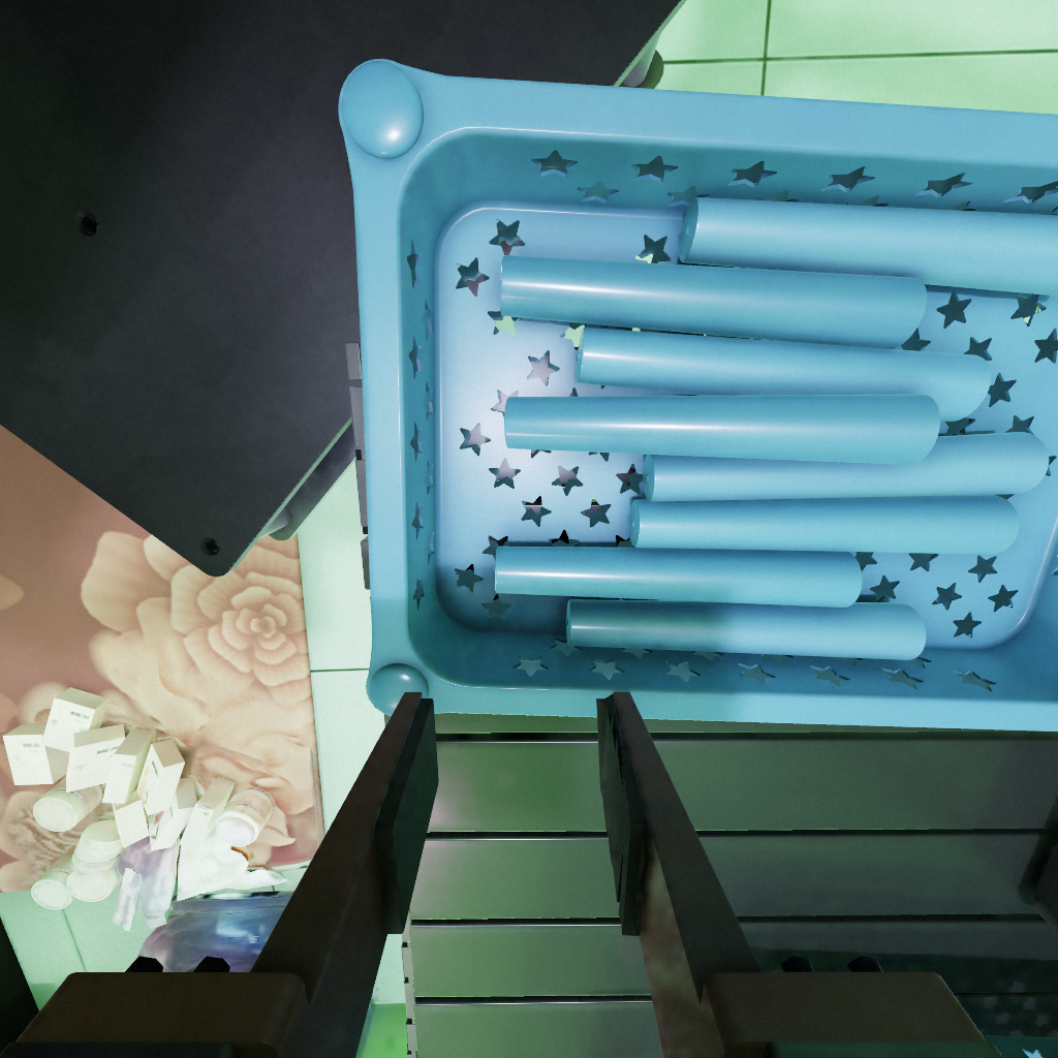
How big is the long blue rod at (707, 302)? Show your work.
Physical size: about 13.0 cm
Opposite edges: (500, 291), (923, 314)
Apparent size = sqrt((923 - 500)^2 + (314 - 291)^2) = 424 px
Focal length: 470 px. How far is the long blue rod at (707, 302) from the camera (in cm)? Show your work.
Depth = focal length * physical size / apparent size = 470 * 13.0 / 424 = 14.4 cm
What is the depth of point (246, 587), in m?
0.705
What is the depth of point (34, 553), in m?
0.688
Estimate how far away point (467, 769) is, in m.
0.234
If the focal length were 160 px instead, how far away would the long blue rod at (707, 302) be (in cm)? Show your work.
Depth = focal length * physical size / apparent size = 160 * 13.0 / 424 = 4.9 cm
